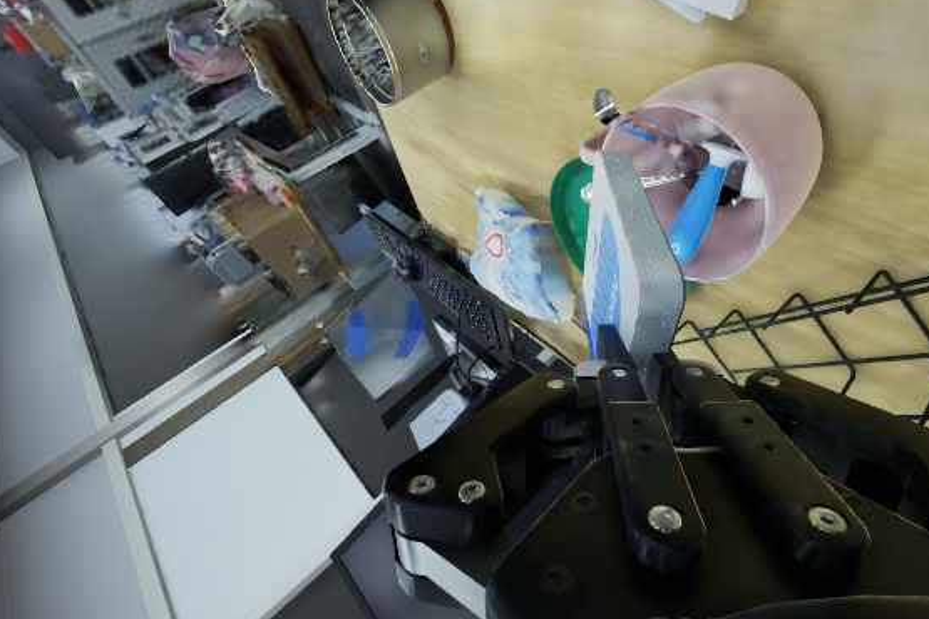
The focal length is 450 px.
sideways alignment to the black wire basket at pixel x=849, y=308:
Right 0.16 m.
Image-frame vertical shift to point the jaws at the pink cup at pixel x=775, y=146:
Up.
closer object to fingertips the spot at pixel x=568, y=27 vs the metal utensil at pixel x=700, y=156:
The metal utensil at pixel x=700, y=156.
gripper line-up move for the spot at pixel x=792, y=47:
Right 0.12 m, up 0.12 m.
the pink cup at pixel x=775, y=146 lateral offset from the jaws:
Right 0.09 m.
axial distance tip to the black wire basket at pixel x=849, y=308:
0.12 m.
